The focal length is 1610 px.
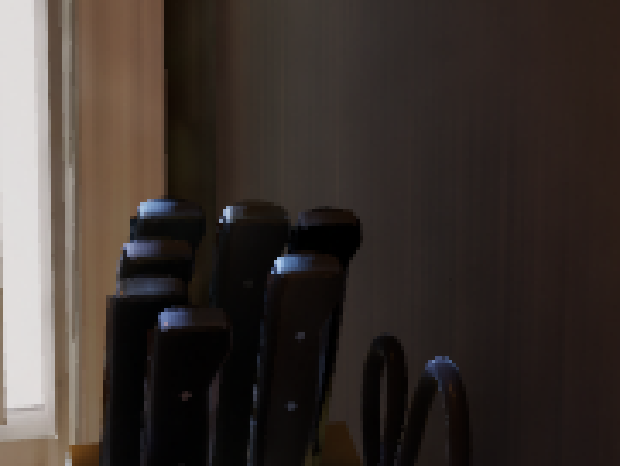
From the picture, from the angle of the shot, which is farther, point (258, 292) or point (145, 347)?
point (258, 292)

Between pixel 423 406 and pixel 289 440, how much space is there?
5.9 cm

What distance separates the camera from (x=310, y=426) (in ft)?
1.829

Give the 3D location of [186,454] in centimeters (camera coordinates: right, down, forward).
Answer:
(-3.8, 6.9, 51.6)

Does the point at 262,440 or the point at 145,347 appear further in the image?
the point at 262,440

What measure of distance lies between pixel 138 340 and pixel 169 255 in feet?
0.097

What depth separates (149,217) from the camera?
54.9 cm

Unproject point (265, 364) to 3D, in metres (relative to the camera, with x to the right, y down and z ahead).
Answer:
(-0.015, 0.044, 0.541)

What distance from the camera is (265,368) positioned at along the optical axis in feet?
1.777

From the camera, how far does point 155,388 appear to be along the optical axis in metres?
0.501

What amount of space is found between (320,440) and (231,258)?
106 millimetres

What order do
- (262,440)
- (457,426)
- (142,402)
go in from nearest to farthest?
(457,426), (142,402), (262,440)

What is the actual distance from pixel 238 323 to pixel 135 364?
0.056 m

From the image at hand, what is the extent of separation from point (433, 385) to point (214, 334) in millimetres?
72

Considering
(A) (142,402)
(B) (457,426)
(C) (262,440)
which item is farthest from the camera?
(C) (262,440)

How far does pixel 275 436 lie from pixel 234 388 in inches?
1.15

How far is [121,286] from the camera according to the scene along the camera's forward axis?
0.505 meters

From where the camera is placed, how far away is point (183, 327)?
19.29 inches

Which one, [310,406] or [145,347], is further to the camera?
[310,406]

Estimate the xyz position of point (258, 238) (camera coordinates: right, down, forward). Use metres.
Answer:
(-0.017, 0.002, 0.542)

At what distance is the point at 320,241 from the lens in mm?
558

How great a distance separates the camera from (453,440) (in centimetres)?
48.7

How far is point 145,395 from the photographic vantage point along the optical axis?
1.662 feet
